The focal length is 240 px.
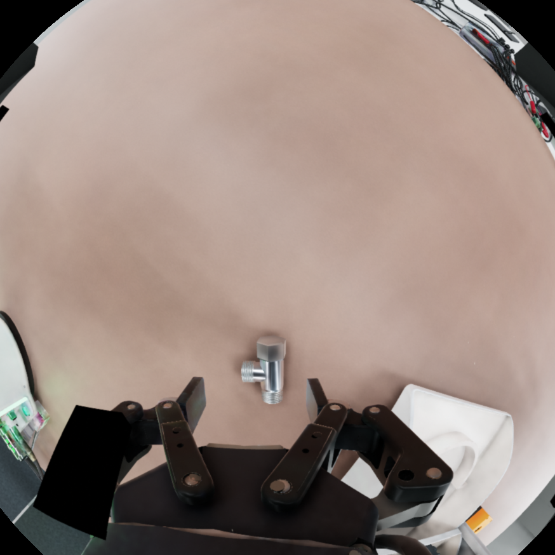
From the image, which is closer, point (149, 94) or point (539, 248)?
point (149, 94)

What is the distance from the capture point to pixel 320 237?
21.1cm

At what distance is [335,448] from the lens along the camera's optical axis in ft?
0.31

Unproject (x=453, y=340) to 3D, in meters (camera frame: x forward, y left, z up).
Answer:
(0.219, -0.200, -0.068)

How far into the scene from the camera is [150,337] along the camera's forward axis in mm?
207

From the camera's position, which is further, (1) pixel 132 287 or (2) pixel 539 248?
(2) pixel 539 248

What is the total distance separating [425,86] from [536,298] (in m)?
0.36

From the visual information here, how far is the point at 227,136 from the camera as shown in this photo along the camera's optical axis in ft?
0.68

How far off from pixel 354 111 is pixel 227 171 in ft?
0.49

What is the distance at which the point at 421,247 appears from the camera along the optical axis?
21.5 centimetres

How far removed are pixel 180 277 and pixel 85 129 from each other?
244 millimetres

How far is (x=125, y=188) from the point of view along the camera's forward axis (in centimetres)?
20.3

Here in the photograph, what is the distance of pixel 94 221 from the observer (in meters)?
0.20

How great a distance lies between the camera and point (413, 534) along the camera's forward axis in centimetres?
20.1

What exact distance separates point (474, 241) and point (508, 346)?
169mm

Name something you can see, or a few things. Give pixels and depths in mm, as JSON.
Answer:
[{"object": "silver metal pipe fitting", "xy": [272, 361], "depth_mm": 187}, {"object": "white curved bracket", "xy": [462, 474], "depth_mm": 190}]

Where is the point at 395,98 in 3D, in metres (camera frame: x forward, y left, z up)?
(0.212, -0.139, 0.216)
